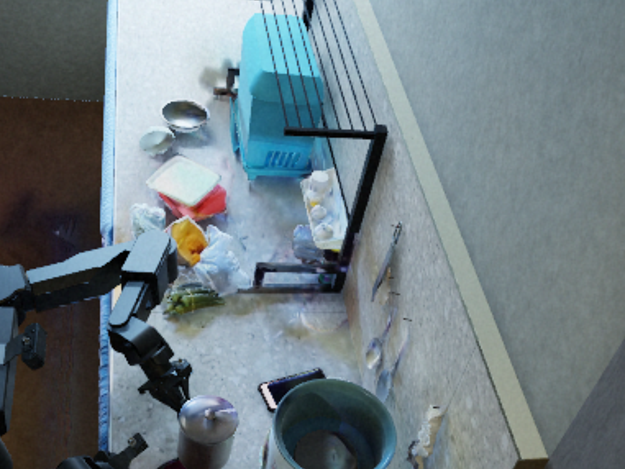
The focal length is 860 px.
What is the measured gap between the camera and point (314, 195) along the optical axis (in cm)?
232.9

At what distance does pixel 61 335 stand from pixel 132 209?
3.631 ft

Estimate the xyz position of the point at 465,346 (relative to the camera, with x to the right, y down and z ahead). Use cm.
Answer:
(26.6, 19.6, 150.1)

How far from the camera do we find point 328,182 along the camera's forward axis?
2391 mm

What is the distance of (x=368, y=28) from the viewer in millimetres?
2184

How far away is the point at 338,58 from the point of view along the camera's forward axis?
2.406 metres

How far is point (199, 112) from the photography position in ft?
9.111

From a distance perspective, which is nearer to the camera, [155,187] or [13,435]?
[155,187]

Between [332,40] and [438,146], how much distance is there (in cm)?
82.3

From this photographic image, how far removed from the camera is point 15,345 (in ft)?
5.683

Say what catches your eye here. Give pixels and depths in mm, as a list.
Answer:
- red plastic container [205,210]: 2409 mm
- hanging steel spoon [371,353]: 2006 mm

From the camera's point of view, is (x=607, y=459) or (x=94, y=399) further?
(x=94, y=399)

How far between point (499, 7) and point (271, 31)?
113.1 centimetres

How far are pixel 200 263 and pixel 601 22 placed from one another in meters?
1.310

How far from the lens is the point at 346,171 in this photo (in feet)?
7.546

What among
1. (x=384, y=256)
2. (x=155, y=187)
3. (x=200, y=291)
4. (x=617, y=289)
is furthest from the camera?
(x=155, y=187)

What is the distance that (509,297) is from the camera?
144.9cm

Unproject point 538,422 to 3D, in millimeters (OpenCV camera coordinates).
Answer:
(354, 294, 1340)
